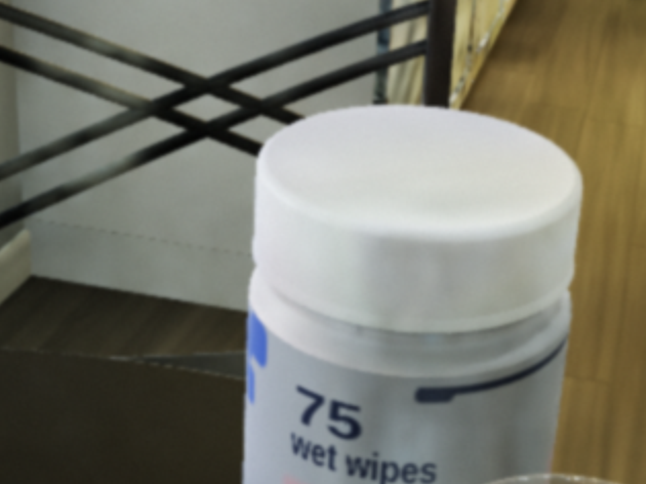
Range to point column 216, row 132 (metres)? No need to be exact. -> 1.16
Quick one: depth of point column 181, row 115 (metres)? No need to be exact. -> 1.15
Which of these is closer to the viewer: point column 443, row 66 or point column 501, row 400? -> point column 501, row 400
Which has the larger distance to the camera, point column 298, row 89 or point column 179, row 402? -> point column 298, row 89
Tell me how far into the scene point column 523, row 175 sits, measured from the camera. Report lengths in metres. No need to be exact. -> 0.40
